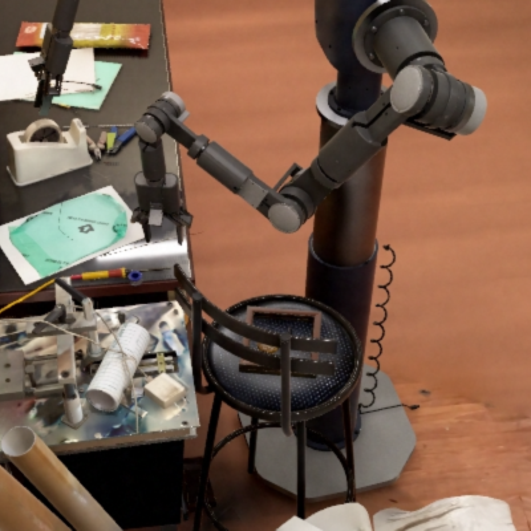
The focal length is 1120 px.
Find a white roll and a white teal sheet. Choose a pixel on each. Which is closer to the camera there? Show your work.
White roll: at (109, 380), depth ≈ 221.1 cm
White teal sheet: at (41, 255), depth ≈ 250.5 cm
Comparison: 221.1 < 250.5
Closer: white roll
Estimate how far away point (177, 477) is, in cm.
253.1
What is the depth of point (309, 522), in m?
2.604
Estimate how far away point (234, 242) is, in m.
3.980
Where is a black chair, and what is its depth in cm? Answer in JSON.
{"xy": [328, 392], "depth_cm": 250.5}
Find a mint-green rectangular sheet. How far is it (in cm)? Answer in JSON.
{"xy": [101, 73], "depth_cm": 302.2}
